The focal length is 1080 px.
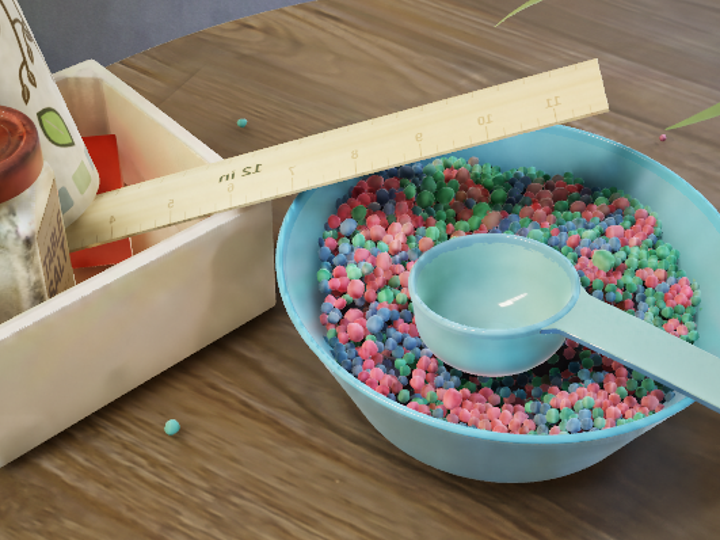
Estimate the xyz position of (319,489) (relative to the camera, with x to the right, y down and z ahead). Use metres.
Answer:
(-0.015, 0.081, 0.397)

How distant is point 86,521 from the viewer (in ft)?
1.27

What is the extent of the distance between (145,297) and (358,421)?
0.09m

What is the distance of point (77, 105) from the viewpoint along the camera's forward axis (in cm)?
49.4

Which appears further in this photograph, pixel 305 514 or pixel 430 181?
pixel 430 181

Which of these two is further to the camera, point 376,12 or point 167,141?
point 376,12

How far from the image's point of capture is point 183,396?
1.406 feet

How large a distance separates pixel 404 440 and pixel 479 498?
4.2cm

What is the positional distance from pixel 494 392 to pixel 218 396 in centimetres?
10.9

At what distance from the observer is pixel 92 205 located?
0.44 metres

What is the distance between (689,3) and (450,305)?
35.8 centimetres

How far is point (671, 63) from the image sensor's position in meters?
0.62

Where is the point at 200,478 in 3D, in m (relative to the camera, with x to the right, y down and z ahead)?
(-0.059, 0.077, 0.400)

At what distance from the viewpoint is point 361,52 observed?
618mm

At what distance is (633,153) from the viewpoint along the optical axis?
442 mm

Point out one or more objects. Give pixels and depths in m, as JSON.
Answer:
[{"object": "yellow wooden ruler", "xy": [541, 101], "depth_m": 0.391}, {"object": "teal measuring scoop", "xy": [479, 300], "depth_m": 0.416}, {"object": "blue bowl", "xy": [502, 457], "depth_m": 0.353}]

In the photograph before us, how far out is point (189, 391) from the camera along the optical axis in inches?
16.96
